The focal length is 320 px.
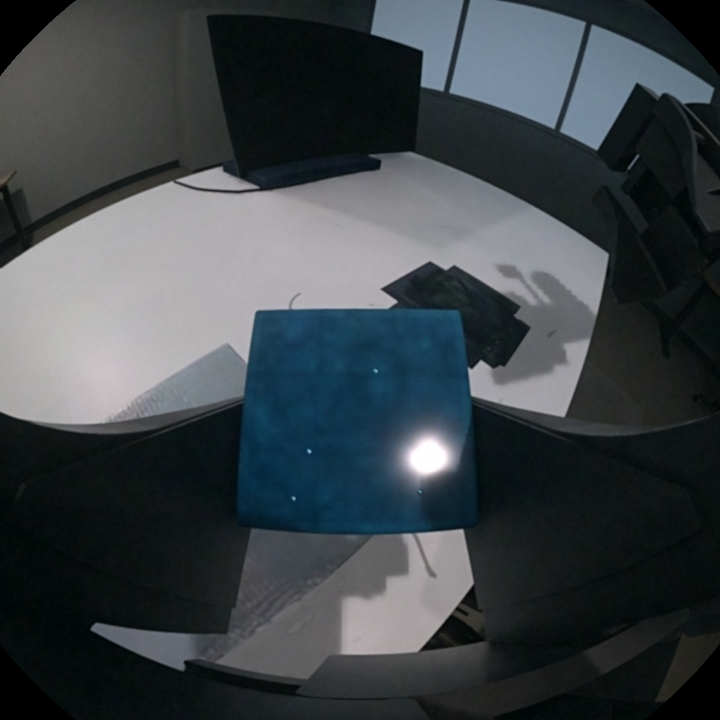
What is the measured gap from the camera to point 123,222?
382 mm

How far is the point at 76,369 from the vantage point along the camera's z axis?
209 mm

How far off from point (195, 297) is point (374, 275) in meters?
0.193

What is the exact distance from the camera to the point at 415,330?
0.083m

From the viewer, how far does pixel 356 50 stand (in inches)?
16.66

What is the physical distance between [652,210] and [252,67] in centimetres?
56.9

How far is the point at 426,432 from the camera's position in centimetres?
7.3

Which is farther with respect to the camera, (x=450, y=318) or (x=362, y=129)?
(x=362, y=129)

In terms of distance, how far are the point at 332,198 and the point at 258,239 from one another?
0.178m

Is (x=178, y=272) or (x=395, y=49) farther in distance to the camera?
(x=395, y=49)

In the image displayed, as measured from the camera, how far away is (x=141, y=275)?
29.9cm

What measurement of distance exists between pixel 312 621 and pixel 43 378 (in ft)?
1.022

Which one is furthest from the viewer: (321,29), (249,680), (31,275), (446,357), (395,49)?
(395,49)

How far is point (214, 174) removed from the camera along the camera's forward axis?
20.80 inches

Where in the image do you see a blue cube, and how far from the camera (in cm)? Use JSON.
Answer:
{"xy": [309, 431], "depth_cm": 7.3}

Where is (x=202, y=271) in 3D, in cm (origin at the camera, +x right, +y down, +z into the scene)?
(-17.5, -9.8, 31.2)

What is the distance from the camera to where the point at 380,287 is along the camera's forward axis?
1.076 ft

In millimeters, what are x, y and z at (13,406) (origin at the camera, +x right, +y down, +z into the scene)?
(-331, 44, 168)
